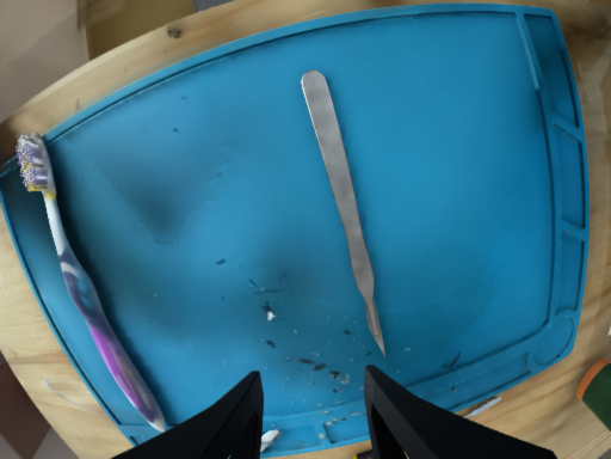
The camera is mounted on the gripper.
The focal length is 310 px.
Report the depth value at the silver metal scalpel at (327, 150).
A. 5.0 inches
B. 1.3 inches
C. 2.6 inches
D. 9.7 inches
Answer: A
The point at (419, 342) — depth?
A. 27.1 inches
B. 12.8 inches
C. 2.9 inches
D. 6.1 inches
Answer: D
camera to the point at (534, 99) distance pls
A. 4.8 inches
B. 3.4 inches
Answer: A
